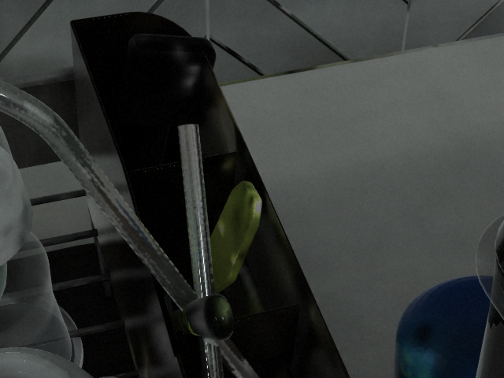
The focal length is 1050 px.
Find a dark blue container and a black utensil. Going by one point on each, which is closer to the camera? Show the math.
Dark blue container: at (405, 365), depth ≈ 38.7 cm
Black utensil: at (176, 79), depth ≈ 49.2 cm
Compare the depths: 38.7 < 49.2
Answer: dark blue container
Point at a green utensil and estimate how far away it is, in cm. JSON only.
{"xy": [246, 219], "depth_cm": 39.5}
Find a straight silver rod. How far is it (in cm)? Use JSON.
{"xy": [197, 217], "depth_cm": 37.1}
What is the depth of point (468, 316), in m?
0.39
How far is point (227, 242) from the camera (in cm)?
40.6
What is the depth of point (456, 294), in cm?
39.6
